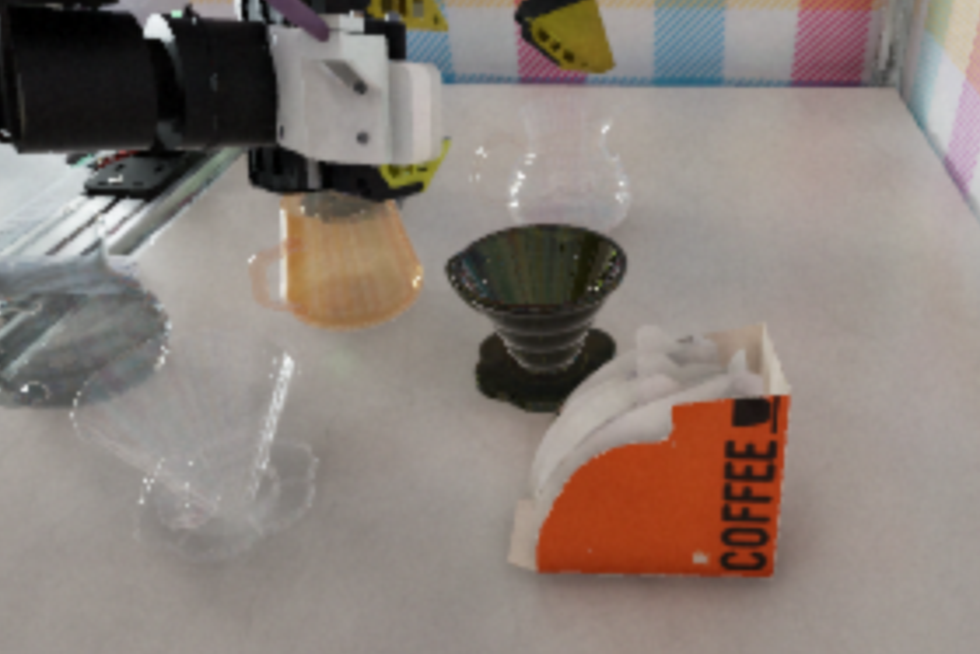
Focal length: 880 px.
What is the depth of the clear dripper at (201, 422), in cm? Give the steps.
Actual size ~ 12.3 cm
Endpoints: (158, 336), (259, 537)
Size in pixels = sqrt((259 - 158)**2 + (537 - 336)**2) = 225 px
Distance = focal length * actual size / size in pixels = 880 * 12.3 / 225 = 48.1 cm
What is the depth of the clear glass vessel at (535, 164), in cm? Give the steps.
Actual size ~ 12.4 cm
Endpoints: (472, 164), (623, 164)
Size in pixels = 623 - 472 = 151 px
Distance = focal length * actual size / size in pixels = 880 * 12.4 / 151 = 72.3 cm
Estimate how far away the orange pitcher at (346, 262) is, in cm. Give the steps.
Actual size ~ 12.1 cm
Endpoints: (248, 262), (422, 262)
Size in pixels = 422 - 248 = 174 px
Distance = focal length * actual size / size in pixels = 880 * 12.1 / 174 = 61.2 cm
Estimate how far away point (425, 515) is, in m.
0.475
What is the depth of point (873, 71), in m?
1.089
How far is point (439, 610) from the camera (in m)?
0.423
